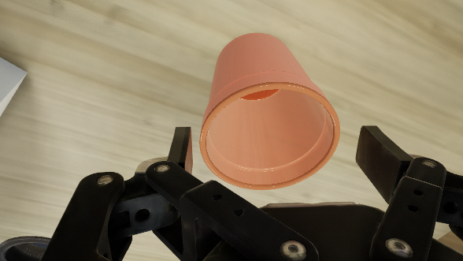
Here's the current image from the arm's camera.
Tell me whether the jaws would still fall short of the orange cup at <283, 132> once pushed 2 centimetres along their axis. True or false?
true
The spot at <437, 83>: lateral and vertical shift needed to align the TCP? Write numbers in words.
right: fifteen centimetres, up: zero centimetres
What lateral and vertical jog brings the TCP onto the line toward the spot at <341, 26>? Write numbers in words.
right: six centimetres, up: five centimetres
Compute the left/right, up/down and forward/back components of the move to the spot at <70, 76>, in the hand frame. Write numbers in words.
left: fourteen centimetres, up: one centimetre, forward: eight centimetres
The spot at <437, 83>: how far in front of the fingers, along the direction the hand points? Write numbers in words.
eight centimetres
